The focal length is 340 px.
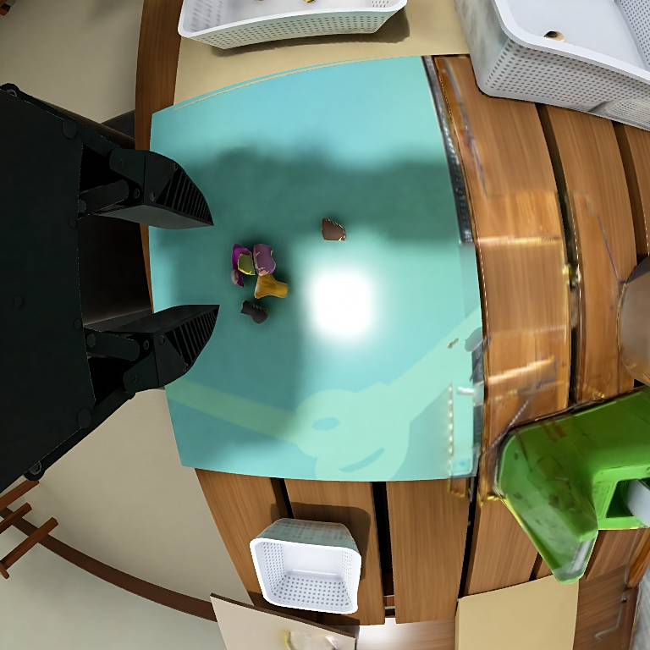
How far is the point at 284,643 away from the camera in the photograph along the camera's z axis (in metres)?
0.236

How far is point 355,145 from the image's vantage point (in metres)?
0.183

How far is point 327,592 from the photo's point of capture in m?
0.227

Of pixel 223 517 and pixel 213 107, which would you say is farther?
pixel 223 517

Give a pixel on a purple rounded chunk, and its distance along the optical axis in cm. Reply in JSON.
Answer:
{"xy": [262, 261], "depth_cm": 19.1}

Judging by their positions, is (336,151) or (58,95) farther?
(58,95)

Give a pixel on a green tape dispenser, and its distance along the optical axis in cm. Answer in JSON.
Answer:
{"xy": [581, 470], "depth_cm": 14.8}

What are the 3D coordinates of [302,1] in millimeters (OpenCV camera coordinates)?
(-16, -234, 164)

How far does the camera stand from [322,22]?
14.4 cm

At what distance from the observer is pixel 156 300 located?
21.8 centimetres

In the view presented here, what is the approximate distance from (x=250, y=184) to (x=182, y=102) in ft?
0.300

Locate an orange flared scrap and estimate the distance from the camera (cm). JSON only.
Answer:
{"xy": [267, 284], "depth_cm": 19.3}

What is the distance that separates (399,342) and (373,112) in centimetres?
14.4

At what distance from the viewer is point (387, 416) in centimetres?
20.9

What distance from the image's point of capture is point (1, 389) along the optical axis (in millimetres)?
43

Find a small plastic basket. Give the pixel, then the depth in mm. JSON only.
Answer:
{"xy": [298, 581], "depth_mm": 238}

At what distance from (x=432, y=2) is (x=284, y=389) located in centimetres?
30.1

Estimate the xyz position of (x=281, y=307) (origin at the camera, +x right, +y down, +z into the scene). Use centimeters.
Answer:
(-2.7, -1.1, 20.6)

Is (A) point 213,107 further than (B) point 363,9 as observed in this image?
Yes

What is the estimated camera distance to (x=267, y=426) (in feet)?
0.729

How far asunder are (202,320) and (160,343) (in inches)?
1.52
